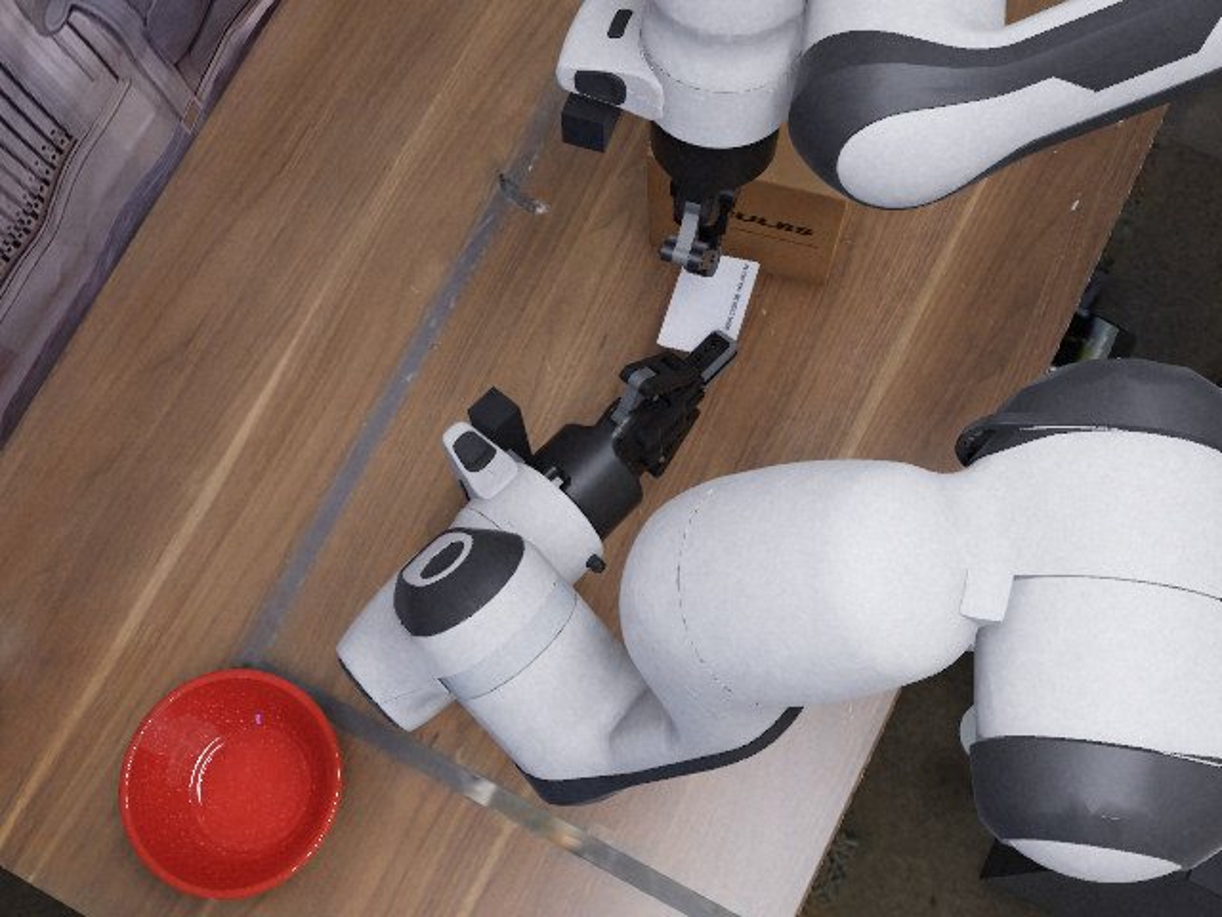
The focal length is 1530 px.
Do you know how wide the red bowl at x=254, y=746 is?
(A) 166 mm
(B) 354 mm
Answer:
A
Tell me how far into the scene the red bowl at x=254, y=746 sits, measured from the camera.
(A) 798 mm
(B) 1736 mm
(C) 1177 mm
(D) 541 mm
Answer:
C
